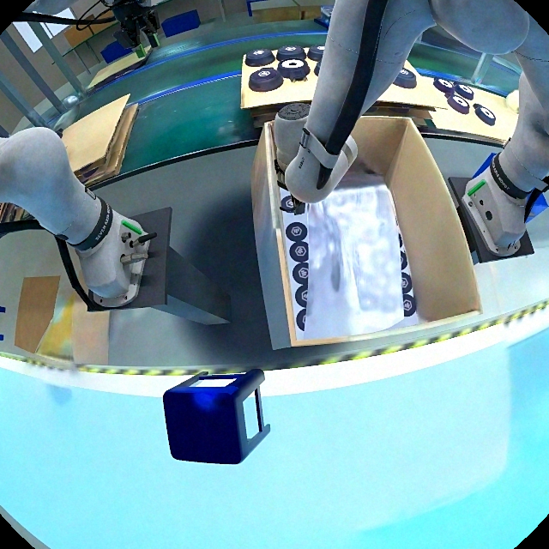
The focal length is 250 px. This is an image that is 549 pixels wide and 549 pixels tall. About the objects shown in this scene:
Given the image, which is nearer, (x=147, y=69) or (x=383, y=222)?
(x=383, y=222)

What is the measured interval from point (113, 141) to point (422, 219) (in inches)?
38.30

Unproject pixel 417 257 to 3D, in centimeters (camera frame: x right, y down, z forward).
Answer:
(38.3, -4.5, 59.8)

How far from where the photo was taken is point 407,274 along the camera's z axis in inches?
25.59

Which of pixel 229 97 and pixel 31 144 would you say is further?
pixel 229 97

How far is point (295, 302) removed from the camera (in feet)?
2.177

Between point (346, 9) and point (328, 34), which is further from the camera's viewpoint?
point (328, 34)

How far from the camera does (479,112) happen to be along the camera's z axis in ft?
1.862

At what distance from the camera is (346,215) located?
2.314ft

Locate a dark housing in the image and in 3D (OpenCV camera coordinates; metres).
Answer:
(286, 67), at (0.031, -0.547, 0.505)

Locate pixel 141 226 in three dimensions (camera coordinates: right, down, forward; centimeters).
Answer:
(-32.2, -11.8, 54.4)

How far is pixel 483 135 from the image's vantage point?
1.823ft

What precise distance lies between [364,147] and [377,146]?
0.039 meters

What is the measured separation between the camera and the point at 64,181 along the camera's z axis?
0.261 m

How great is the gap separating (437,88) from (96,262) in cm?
122.3

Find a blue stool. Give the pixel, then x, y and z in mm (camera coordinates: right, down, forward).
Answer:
(189,407), at (-277, 433, 704)

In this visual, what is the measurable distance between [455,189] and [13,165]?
0.846 m

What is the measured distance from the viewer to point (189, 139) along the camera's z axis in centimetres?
63.2

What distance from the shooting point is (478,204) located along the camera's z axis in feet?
1.484

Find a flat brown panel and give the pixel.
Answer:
(48, 308)
